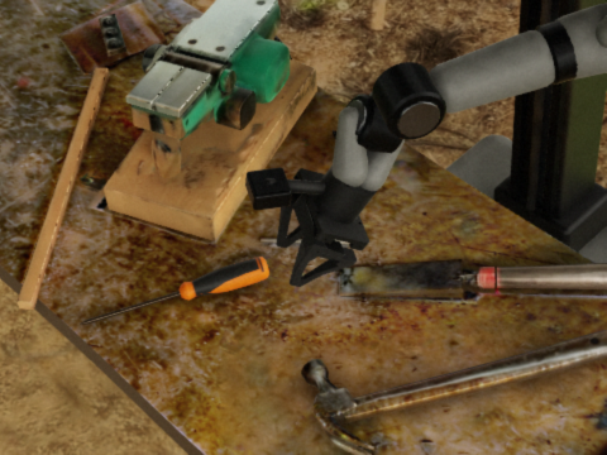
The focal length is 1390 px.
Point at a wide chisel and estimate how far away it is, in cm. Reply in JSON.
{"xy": [380, 285], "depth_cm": 164.2}
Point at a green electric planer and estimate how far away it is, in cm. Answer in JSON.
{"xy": [202, 73], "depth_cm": 169.0}
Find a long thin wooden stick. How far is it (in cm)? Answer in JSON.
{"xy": [91, 101], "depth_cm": 190.5}
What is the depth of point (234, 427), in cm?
154.5
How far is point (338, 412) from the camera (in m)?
1.512
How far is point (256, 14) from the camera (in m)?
1.783
